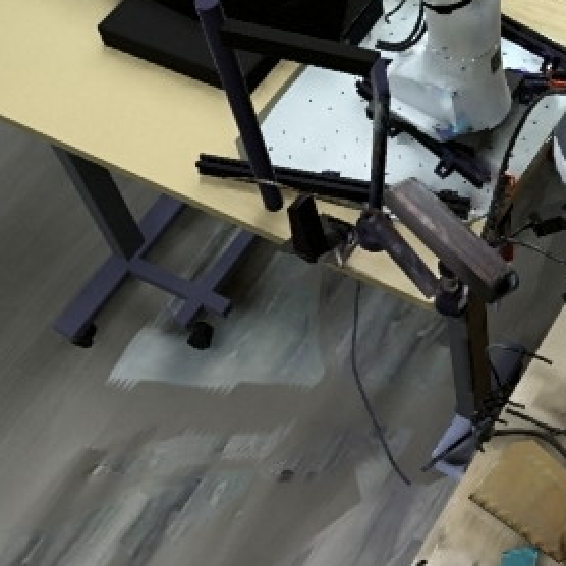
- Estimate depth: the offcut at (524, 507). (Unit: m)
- 1.26 m
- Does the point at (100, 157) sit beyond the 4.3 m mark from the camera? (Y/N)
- N
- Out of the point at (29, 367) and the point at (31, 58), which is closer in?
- the point at (31, 58)
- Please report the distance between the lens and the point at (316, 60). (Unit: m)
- 1.35 m
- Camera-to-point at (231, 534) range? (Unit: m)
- 2.27 m
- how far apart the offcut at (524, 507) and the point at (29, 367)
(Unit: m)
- 1.66 m
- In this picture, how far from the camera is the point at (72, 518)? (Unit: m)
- 2.37 m
